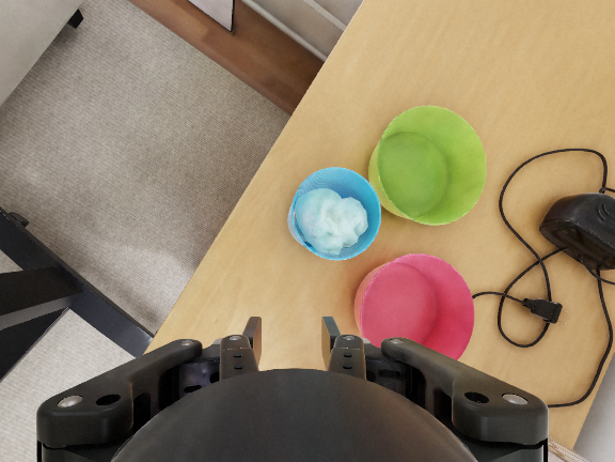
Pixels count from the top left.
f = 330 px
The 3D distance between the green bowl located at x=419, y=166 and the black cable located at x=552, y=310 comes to 22.1 cm.
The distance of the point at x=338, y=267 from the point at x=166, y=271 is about 80.6 cm.
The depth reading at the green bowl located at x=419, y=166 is 37.4 cm.
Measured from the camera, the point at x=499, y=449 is 8.5 cm away.
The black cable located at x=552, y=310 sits 38.2 cm from the camera.
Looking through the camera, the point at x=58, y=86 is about 94.2 cm away.
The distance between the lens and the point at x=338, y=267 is 34.9 cm.
